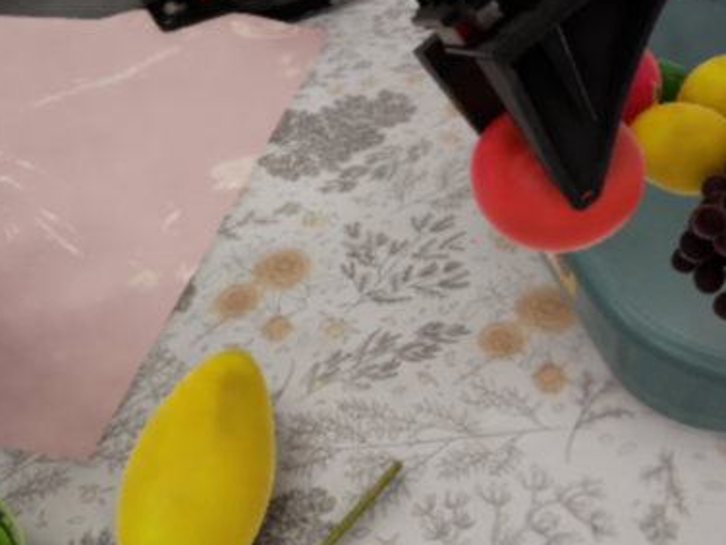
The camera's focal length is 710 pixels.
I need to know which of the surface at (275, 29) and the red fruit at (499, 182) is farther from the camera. the surface at (275, 29)
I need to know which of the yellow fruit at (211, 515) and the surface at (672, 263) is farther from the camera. the surface at (672, 263)
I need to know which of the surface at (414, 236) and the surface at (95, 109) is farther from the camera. the surface at (95, 109)
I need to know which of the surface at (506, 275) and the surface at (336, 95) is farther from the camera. the surface at (336, 95)
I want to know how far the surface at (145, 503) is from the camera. 31.3 cm
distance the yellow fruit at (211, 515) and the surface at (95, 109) 46.9 cm
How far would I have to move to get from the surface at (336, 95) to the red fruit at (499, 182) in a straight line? 38.1 cm
